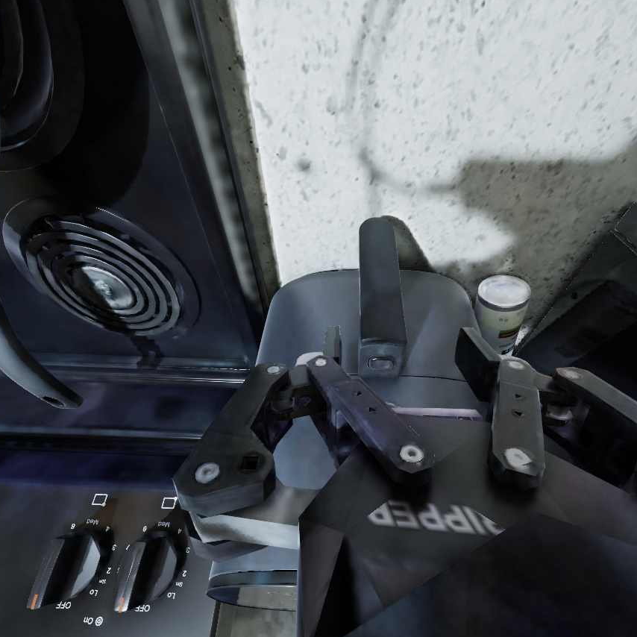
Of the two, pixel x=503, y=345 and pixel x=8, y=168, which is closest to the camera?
pixel x=8, y=168

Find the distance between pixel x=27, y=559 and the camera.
29.7 cm

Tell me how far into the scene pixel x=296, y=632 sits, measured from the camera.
4.7 cm

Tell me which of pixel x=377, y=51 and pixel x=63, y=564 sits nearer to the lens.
pixel x=377, y=51

